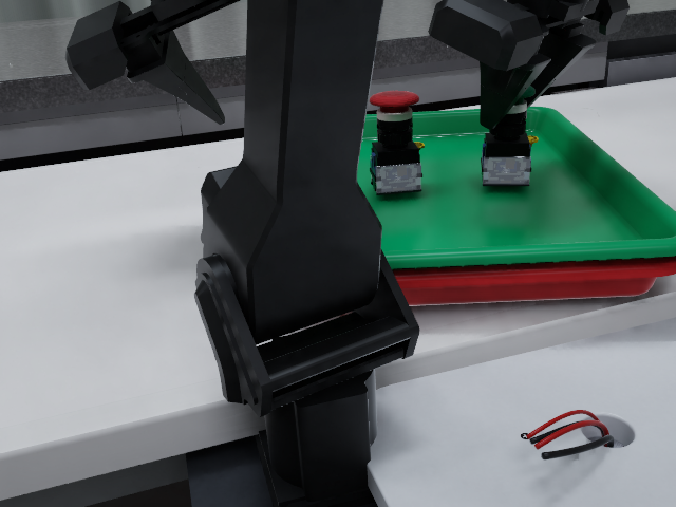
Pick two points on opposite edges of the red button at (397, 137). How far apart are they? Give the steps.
Actual size ≈ 7.8 cm
Edge pixels: (397, 90), (397, 193)
Apparent size = 193 - 90 = 103 px
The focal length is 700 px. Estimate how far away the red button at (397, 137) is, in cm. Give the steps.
Distance = focal length * actual size / apparent size = 700 * 7.8 / 103 = 53.0 cm
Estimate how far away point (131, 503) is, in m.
1.025
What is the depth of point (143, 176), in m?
0.719
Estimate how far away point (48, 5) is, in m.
1.361
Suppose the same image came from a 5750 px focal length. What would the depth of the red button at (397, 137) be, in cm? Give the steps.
Distance = focal length * actual size / apparent size = 5750 * 7.8 / 103 = 435.4 cm
